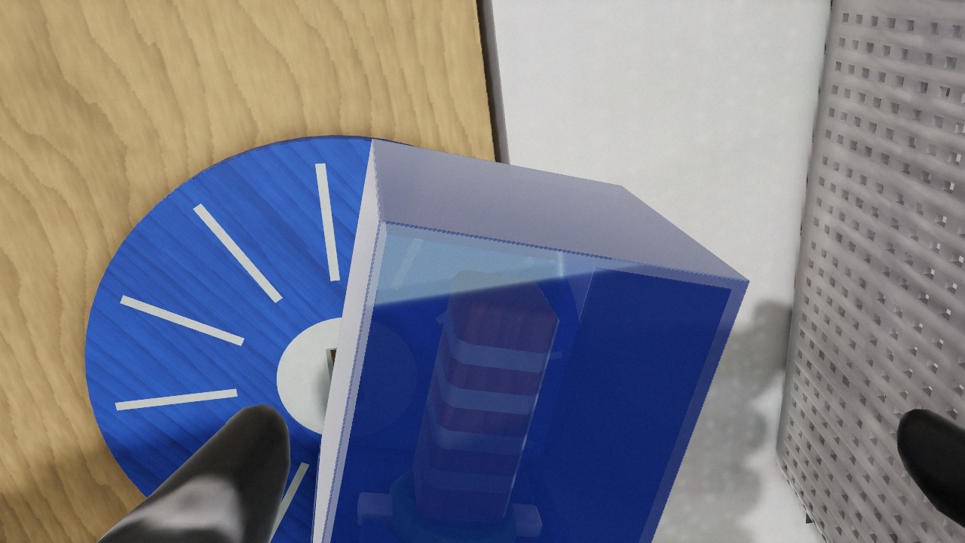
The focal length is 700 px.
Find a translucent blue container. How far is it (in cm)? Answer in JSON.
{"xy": [479, 310], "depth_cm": 9.9}
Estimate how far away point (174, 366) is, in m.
0.154
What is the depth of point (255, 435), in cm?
8.6
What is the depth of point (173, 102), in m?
0.138
